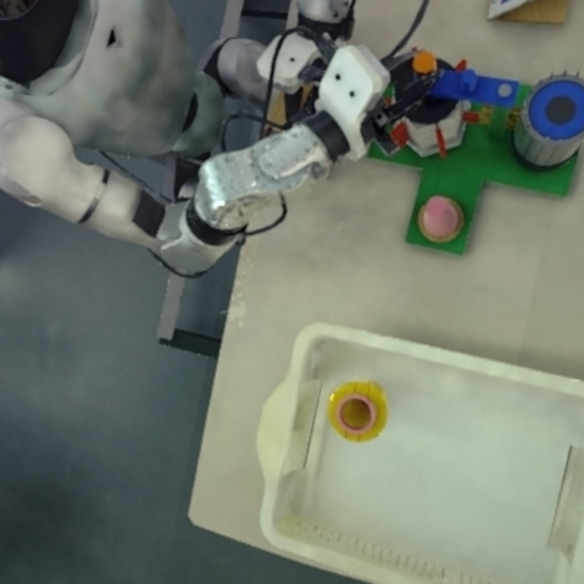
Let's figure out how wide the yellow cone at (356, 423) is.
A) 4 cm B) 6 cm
B
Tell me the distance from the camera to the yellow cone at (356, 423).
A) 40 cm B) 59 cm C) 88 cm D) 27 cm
B
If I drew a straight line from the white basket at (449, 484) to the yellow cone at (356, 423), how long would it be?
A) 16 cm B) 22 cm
A
